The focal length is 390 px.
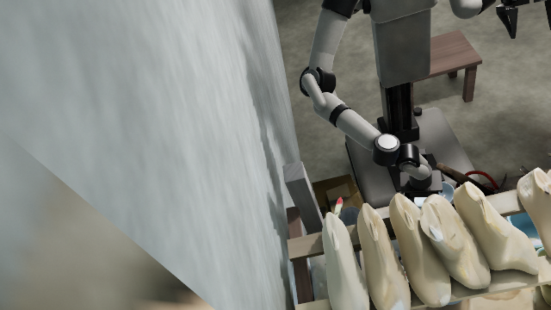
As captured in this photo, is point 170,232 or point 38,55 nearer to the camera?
point 38,55

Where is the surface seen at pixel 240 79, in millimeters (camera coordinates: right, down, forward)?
(-95, -206, 1063)

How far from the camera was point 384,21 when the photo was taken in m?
1.14

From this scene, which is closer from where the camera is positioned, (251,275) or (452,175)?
(251,275)

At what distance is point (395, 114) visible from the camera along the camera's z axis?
164.4 cm

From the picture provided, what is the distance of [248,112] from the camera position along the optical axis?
1.05m

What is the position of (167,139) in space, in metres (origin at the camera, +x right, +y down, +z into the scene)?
(-0.137, -0.019, 0.493)

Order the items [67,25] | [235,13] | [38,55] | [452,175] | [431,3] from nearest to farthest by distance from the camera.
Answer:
[38,55] < [67,25] < [431,3] < [452,175] < [235,13]

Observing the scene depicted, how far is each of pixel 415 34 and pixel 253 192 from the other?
2.455 feet

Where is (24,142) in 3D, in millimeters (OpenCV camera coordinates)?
(-170, -8, 264)

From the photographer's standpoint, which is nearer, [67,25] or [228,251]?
[67,25]

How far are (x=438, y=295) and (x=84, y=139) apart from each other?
2.303ft

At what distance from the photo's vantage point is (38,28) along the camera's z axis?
0.31m

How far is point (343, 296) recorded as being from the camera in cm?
79.8

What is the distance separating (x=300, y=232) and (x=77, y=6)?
0.76m

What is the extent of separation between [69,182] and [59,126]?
1.79 inches

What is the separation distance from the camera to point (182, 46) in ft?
2.13

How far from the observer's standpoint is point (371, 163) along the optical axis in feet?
5.76

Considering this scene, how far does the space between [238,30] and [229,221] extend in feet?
2.56

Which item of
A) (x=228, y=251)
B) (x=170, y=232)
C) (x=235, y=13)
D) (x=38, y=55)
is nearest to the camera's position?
(x=38, y=55)

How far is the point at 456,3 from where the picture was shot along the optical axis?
3.643 ft

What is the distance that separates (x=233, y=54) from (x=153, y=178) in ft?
2.28

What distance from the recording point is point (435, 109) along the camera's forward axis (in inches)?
72.67
